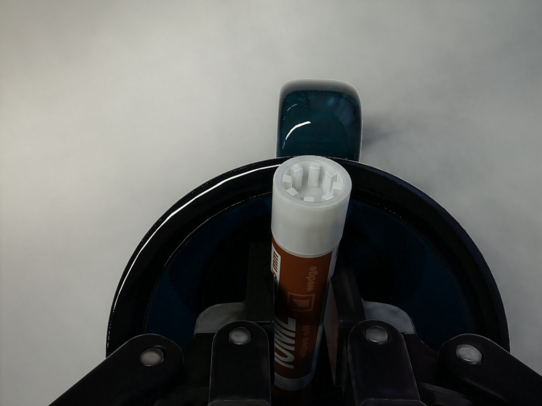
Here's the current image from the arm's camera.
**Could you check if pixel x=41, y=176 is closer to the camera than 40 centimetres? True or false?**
True

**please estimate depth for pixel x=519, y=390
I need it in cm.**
Approximately 9.6 centimetres

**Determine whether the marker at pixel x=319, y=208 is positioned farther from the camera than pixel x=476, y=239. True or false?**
False

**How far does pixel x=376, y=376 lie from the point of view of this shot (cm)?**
Approximately 9.9 centimetres

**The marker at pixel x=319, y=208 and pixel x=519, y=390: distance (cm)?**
Approximately 5.2 centimetres

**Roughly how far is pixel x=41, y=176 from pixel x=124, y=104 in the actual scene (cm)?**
Approximately 4.9 centimetres

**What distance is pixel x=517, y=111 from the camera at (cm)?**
Approximately 22.5 centimetres

